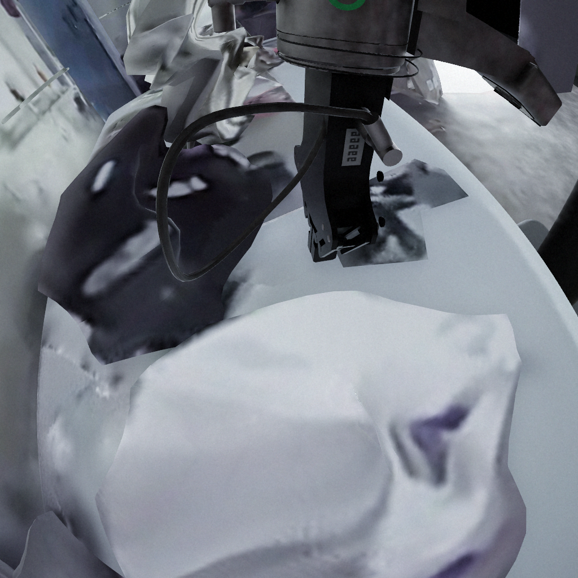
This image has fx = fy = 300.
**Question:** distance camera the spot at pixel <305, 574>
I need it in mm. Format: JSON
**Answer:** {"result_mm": 103}

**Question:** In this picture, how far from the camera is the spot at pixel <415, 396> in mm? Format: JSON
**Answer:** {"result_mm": 138}

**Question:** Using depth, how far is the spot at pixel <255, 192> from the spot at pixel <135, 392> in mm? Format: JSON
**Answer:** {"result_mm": 198}

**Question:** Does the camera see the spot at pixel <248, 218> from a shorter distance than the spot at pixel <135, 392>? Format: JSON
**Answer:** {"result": false}

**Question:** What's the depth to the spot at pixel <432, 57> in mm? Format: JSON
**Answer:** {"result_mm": 94}

